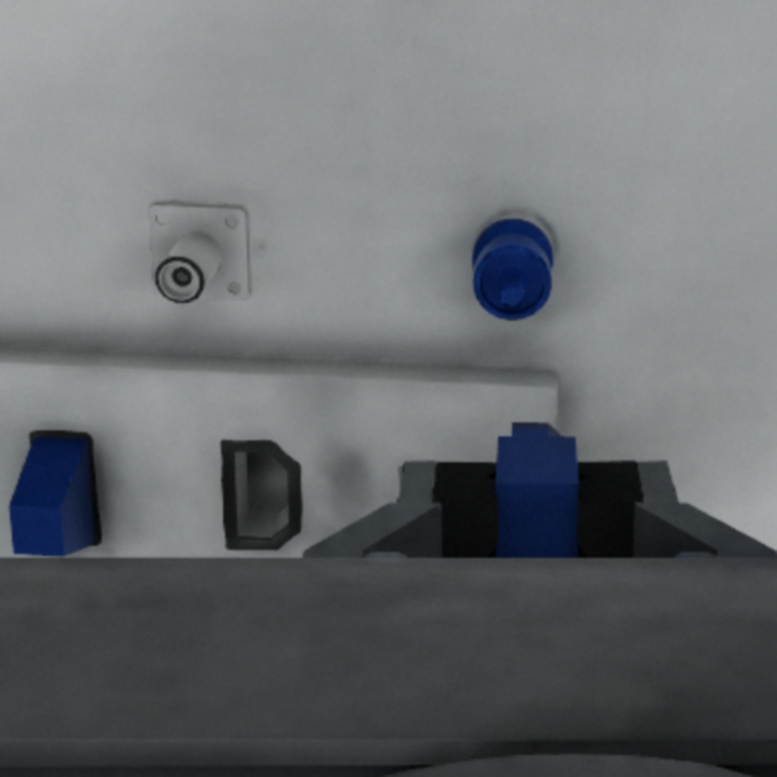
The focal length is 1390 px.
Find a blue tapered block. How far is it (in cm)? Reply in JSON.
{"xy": [38, 520], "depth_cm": 24.6}
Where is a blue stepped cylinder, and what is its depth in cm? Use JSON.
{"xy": [503, 283], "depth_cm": 23.7}
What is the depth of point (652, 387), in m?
0.262
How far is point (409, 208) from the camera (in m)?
0.249
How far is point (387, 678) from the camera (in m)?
0.142
